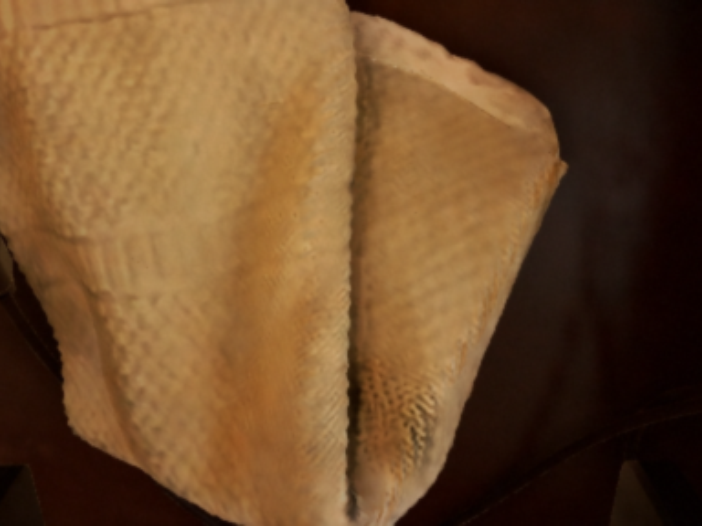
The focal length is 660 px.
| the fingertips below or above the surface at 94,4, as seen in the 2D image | below |
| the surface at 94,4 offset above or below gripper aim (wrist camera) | 6.5 cm up |
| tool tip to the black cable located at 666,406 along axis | 6.8 cm |
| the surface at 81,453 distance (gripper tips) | 17.2 cm |
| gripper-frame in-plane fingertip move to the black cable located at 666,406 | 9.1 cm to the right / 4.1 cm down |
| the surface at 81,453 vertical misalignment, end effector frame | 9.1 cm down |
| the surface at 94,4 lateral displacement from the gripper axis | 5.8 cm to the left |
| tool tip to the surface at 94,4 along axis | 8.2 cm |
